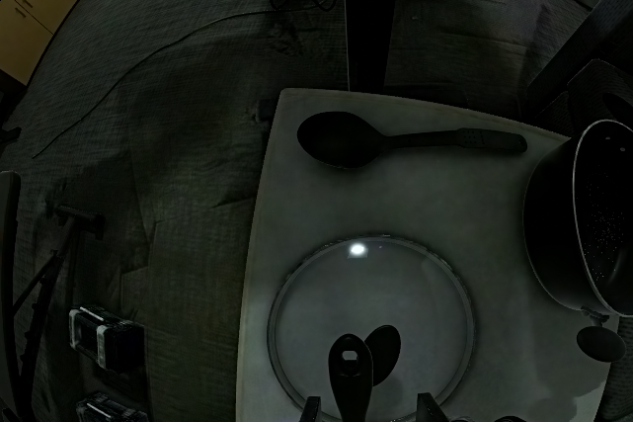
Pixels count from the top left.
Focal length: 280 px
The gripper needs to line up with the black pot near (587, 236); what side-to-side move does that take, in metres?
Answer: right 0.327 metres
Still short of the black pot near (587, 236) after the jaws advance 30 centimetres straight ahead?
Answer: nope
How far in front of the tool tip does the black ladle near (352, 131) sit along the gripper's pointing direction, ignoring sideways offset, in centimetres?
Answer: ~15.9 centimetres
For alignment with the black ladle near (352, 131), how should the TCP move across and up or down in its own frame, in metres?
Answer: left 0.006 metres and up 0.230 metres
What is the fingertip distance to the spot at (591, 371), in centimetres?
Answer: ~40.1 centimetres
